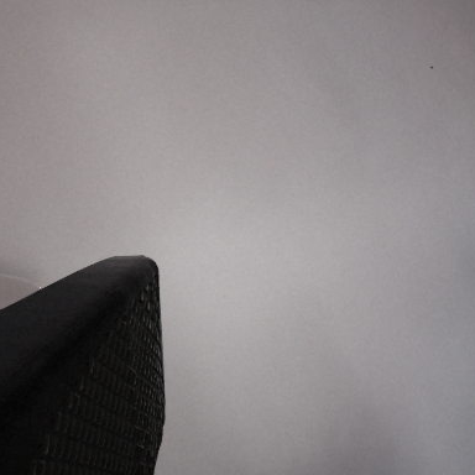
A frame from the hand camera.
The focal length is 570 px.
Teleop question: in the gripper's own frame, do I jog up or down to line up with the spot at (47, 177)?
down

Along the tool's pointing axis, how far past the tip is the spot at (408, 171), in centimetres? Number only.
33.5

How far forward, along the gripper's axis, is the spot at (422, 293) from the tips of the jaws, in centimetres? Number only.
27.5

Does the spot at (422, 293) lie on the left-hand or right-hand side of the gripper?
right

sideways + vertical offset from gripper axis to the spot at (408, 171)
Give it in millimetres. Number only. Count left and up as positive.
[-100, -57]

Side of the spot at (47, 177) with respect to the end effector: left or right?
left

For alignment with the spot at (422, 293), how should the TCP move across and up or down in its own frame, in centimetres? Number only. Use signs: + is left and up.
[-10.0, -12.5]

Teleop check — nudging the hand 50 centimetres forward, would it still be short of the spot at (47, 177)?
no

